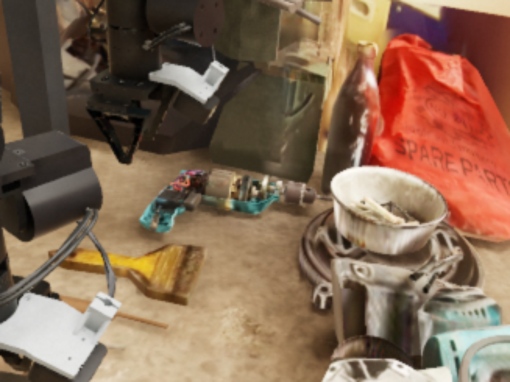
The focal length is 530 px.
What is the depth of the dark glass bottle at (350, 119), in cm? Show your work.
Real size: about 7.4 cm
Opposite edges: (330, 116), (377, 124)
Size in pixels = sqrt((377 - 330)^2 + (124 - 116)^2) = 48 px
Depth = focal length * real size / size in pixels = 530 * 7.4 / 48 = 81.7 cm
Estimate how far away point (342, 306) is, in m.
0.536
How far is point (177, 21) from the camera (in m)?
0.527
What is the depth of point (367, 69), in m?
0.786
